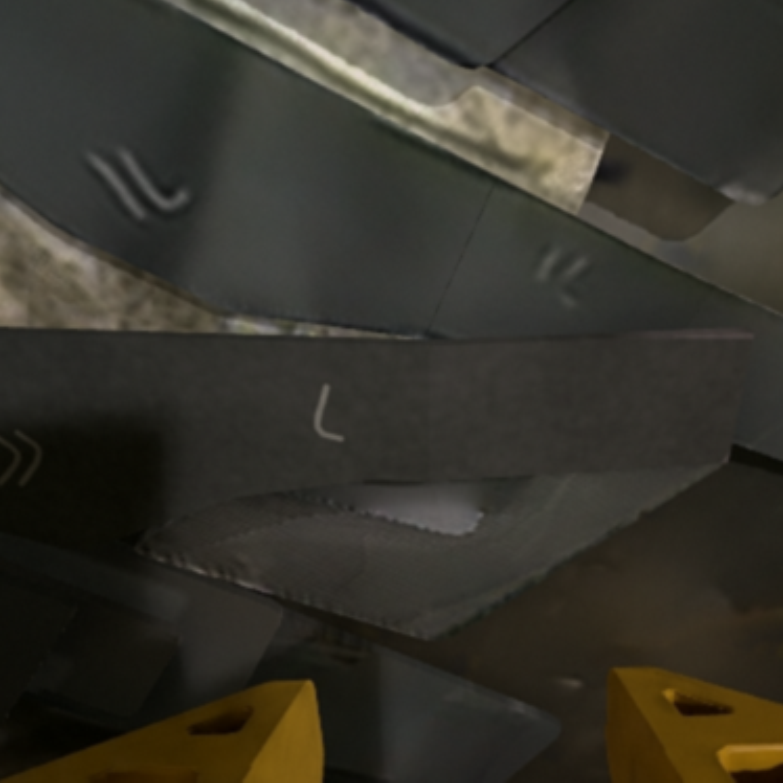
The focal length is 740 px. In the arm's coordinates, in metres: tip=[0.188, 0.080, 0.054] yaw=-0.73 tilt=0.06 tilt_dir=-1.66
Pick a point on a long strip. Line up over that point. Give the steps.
Long strip: pixel (99, 147)
Where the gripper would land: (449, 479)
Gap right in the image ~ -0.050 m
Gap up in the image ~ 0.063 m
Image right, in the arm's axes = (cos(yaw), sin(yaw)) = (cos(-0.73), sin(-0.73)) = (0.745, -0.667)
Image up, in the arm's axes = (-sin(yaw), cos(yaw)) = (0.667, 0.745)
Move = gap right * image right + gap up * image up = -0.050 * (0.745, -0.667) + 0.063 * (0.667, 0.745) = (0.005, 0.080) m
Goal = tip + move = (0.188, 0.080) + (0.005, 0.080) = (0.193, 0.160) m
Distance to move = sqrt(0.005**2 + 0.080**2) = 0.080 m
Lined up before the move (within 0.02 m)? 0.080 >= 0.02, so no
